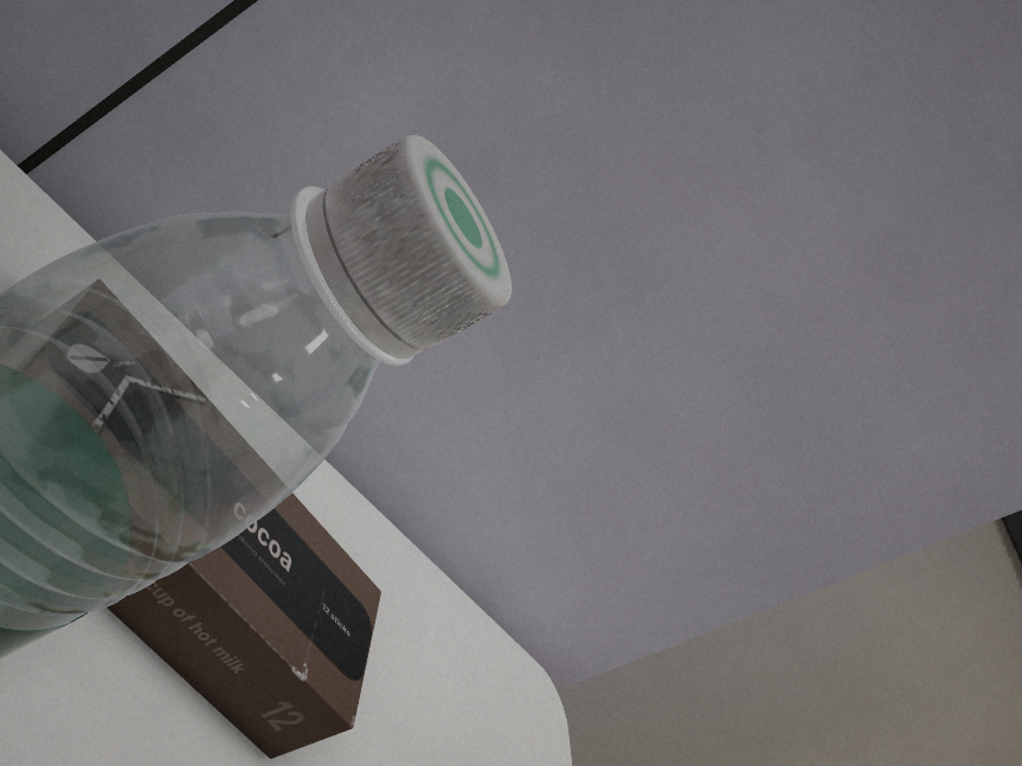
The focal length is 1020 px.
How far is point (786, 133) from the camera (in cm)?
37.0
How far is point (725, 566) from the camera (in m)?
0.527
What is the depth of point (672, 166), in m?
0.377
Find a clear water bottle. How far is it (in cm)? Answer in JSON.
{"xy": [83, 465], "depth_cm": 15.6}
